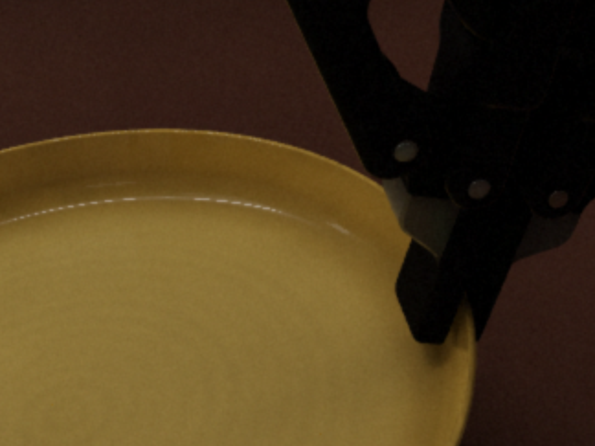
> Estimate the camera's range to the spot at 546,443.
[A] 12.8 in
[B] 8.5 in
A
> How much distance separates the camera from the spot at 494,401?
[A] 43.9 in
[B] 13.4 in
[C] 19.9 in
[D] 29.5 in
B
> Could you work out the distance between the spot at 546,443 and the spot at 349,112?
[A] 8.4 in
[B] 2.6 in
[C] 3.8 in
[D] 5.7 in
D
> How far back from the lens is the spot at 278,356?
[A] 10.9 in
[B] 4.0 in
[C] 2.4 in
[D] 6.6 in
A
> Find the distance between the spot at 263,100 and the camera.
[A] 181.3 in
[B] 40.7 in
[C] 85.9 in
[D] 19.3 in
D
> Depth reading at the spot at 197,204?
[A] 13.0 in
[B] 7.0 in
A
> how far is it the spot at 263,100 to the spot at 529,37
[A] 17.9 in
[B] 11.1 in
B
